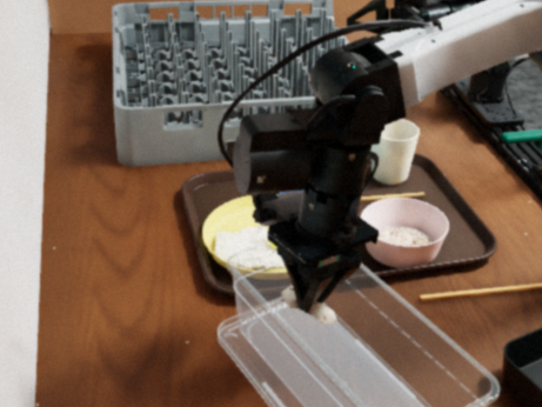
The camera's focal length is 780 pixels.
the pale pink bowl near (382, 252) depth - 40 inches
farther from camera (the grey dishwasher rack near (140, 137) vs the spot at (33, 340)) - the grey dishwasher rack near (140, 137)
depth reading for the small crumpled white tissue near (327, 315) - 32 inches
